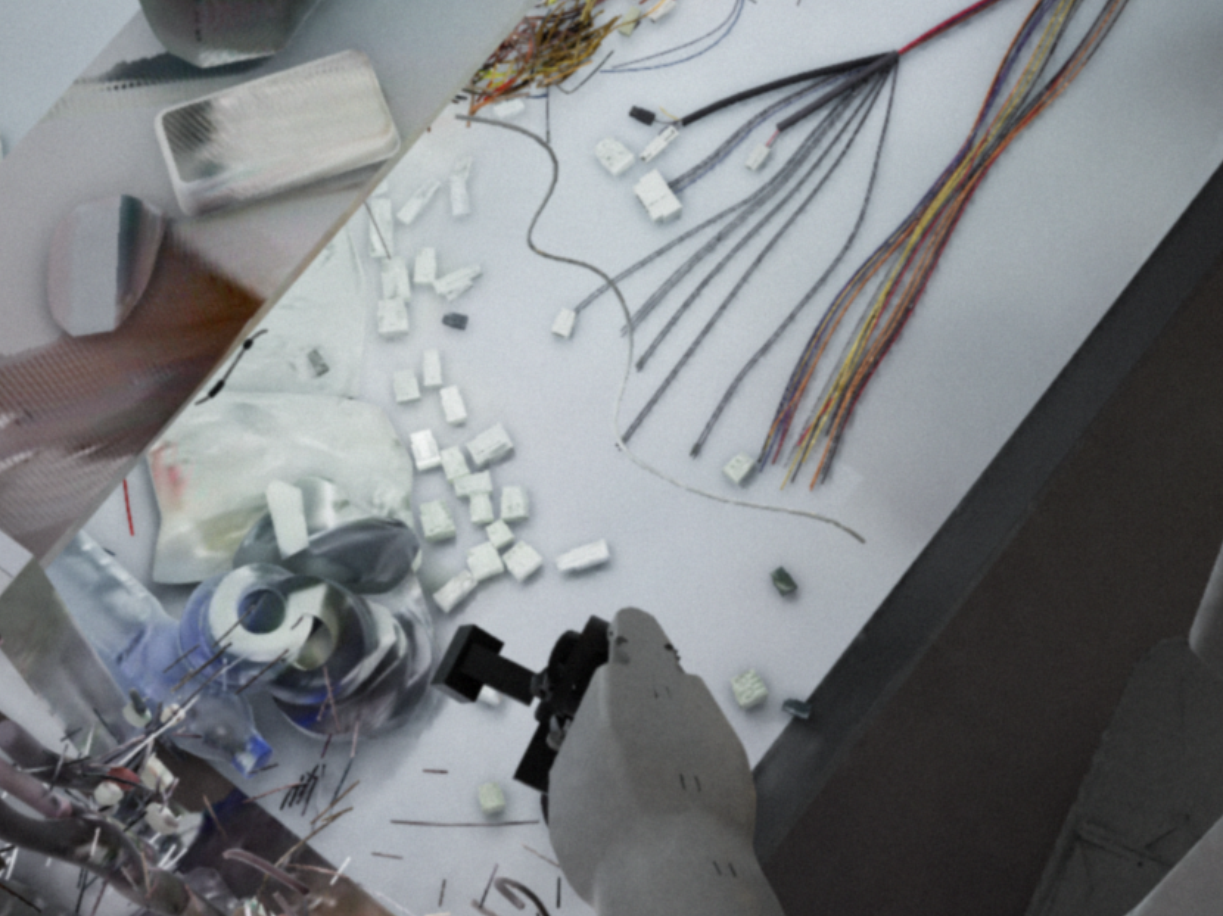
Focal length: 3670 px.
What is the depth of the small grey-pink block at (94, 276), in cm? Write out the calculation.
Actual size ≈ 8.6 cm
Endpoints: (77, 335), (120, 194)
Size in pixels = √((120 - 77)² + (335 - 194)²) = 147 px
Distance from the camera = focal length × actual size / size in pixels = 3670 × 8.6 / 147 = 214.7 cm
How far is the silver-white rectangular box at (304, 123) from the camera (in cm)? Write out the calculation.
Actual size ≈ 13.3 cm
Endpoints: (168, 168), (384, 98)
Size in pixels = √((384 - 168)² + (168 - 98)²) = 227 px
Distance from the camera = focal length × actual size / size in pixels = 3670 × 13.3 / 227 = 215.0 cm
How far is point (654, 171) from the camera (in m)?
2.555
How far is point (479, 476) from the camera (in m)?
2.480
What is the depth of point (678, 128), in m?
2.576
